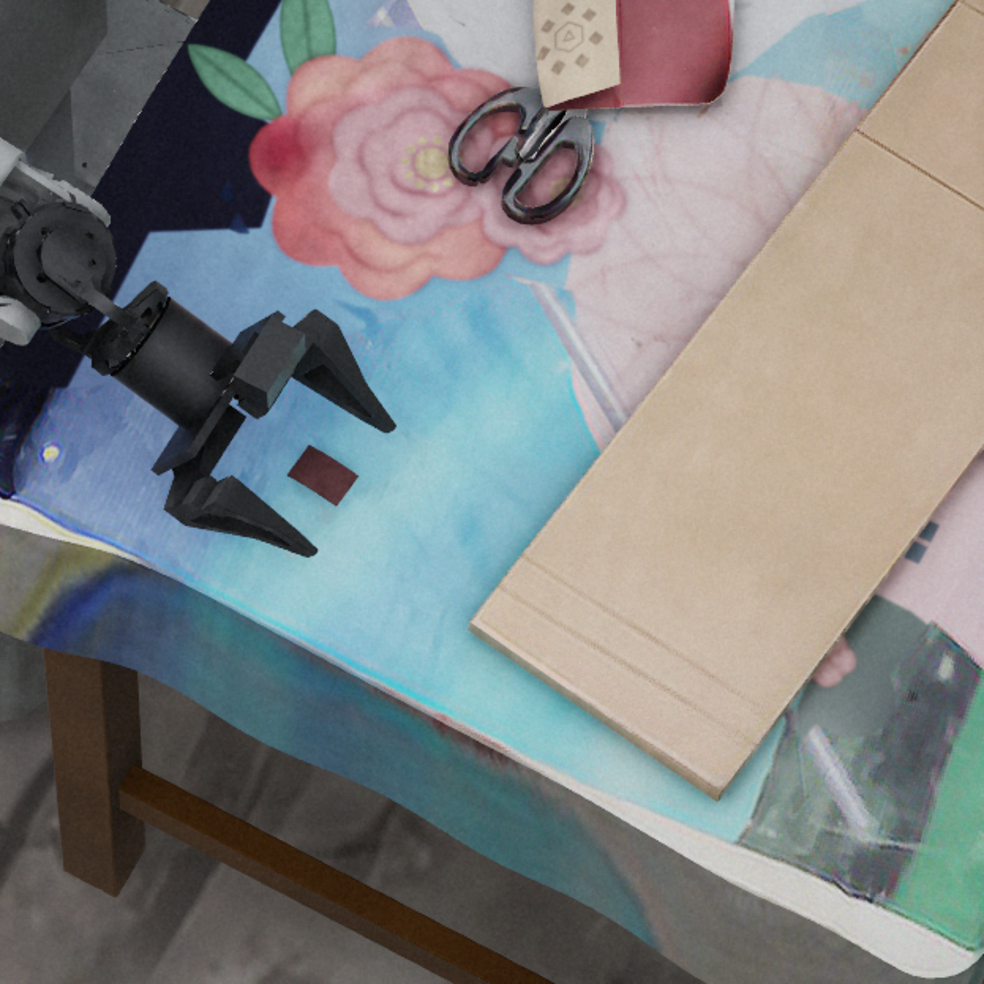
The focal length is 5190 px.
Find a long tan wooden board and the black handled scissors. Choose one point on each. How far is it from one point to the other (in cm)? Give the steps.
Long tan wooden board: at (782, 552), depth ~ 306.3 cm
Black handled scissors: at (552, 125), depth ~ 318.5 cm
Gap in the image plane ~ 29.0 cm
Depth gap = 318.5 - 306.3 = 12.2 cm
Distance = sqrt(gap in the image plane**2 + depth gap**2) = sqrt(29.0**2 + 12.2**2) = 31.5 cm
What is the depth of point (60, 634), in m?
3.217
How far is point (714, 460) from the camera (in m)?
3.086
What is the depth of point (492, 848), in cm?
317.8
